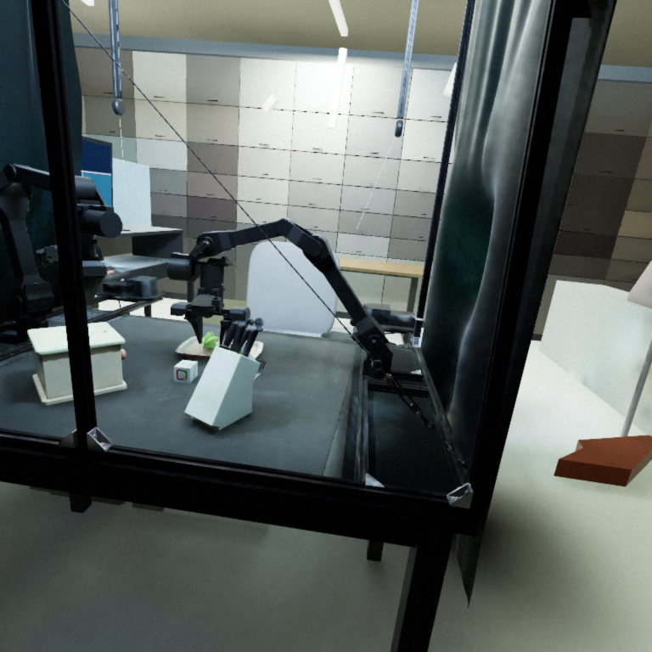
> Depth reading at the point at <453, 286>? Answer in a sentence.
The point at <453, 286> sits about 39.5 inches away.
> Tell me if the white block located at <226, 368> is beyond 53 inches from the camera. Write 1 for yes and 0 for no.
0
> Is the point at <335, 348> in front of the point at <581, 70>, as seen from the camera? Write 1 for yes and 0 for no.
0
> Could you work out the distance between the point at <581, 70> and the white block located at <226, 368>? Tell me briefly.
~26.0 inches
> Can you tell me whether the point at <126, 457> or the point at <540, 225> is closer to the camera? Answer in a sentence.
That would be the point at <540, 225>.
